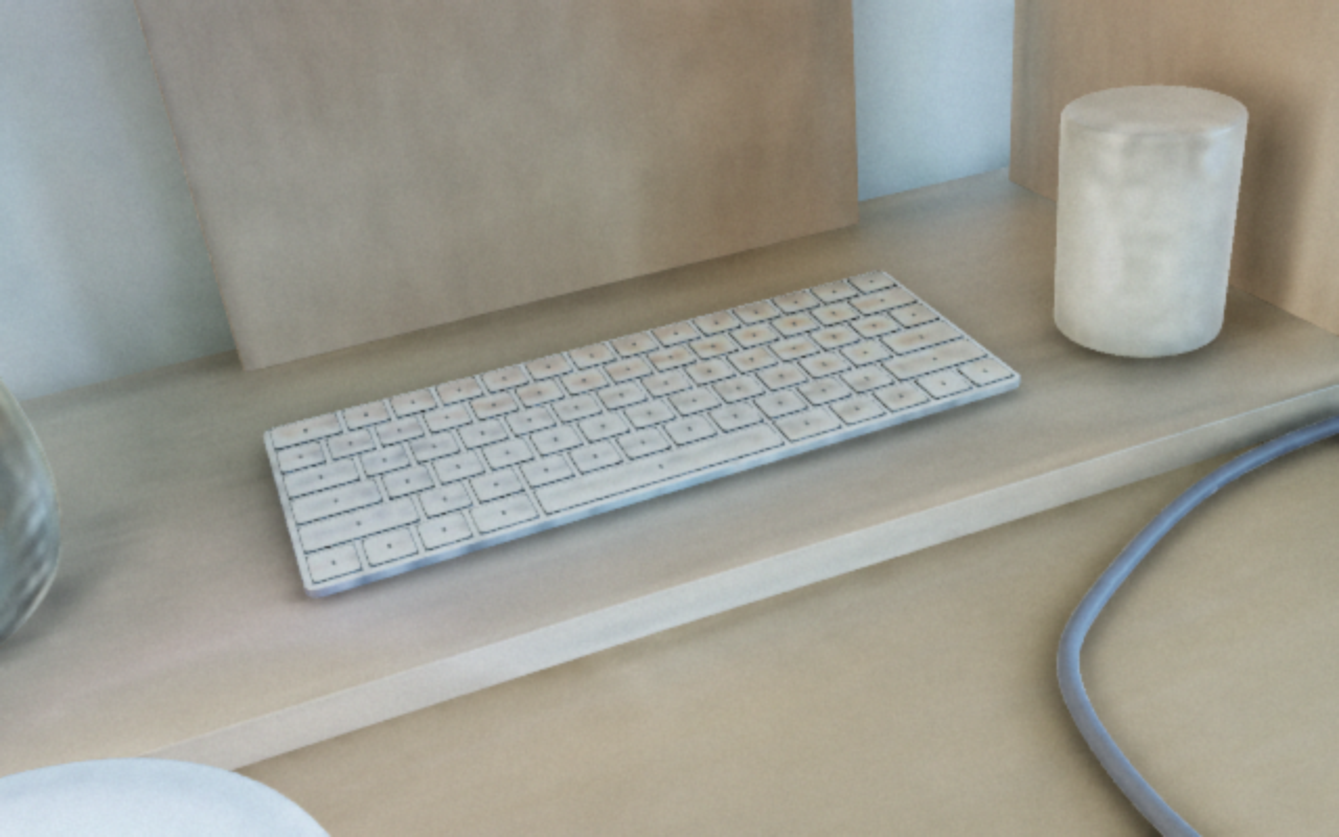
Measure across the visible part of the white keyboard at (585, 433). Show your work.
Real size ~ 27.1 cm
Edge pixels: (284, 516), (960, 330)
Size in pixels = sqrt((960 - 284)**2 + (516 - 330)**2) = 701 px
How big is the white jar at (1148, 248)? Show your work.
Real size ~ 10.6 cm
Edge pixels: (1145, 357), (1154, 86)
Size in pixels = sqrt((1154 - 1145)**2 + (357 - 86)**2) = 271 px
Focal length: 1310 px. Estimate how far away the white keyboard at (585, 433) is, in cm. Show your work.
Depth = focal length * real size / size in pixels = 1310 * 27.1 / 701 = 50.6 cm
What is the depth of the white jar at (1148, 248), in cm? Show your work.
Depth = focal length * real size / size in pixels = 1310 * 10.6 / 271 = 51.2 cm
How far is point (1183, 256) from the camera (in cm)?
48.9
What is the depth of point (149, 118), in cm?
57.5
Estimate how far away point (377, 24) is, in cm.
53.2
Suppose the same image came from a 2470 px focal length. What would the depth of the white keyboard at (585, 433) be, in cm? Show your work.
Depth = focal length * real size / size in pixels = 2470 * 27.1 / 701 = 95.5 cm
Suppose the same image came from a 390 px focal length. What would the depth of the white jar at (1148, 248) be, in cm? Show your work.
Depth = focal length * real size / size in pixels = 390 * 10.6 / 271 = 15.3 cm
